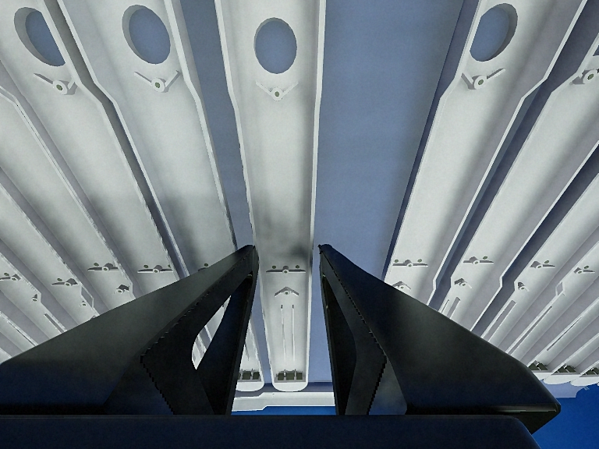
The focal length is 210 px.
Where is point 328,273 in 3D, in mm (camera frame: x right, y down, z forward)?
(10, 18, 74)

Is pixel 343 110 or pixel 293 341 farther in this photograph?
pixel 293 341

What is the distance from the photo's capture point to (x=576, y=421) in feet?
0.648

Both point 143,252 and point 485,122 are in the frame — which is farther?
point 143,252

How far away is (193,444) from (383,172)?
0.095 meters

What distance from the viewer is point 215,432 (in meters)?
0.021

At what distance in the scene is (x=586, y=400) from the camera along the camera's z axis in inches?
8.31

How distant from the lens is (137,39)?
0.218 feet

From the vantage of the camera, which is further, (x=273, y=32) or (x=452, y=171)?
(x=452, y=171)

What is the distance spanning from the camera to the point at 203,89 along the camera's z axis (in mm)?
74

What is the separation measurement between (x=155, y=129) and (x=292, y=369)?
0.611ft

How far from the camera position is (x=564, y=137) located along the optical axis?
0.082 metres

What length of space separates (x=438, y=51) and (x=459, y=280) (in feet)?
0.380

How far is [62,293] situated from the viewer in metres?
0.123

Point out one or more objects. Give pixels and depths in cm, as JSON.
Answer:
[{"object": "long plastic casing", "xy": [575, 266], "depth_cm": 10.9}, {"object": "long white plastic strip", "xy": [277, 150], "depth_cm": 8.3}]

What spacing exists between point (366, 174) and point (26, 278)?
17.8 cm

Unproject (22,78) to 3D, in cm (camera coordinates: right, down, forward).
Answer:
(-8.9, -4.7, 6.7)

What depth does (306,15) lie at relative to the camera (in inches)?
2.40
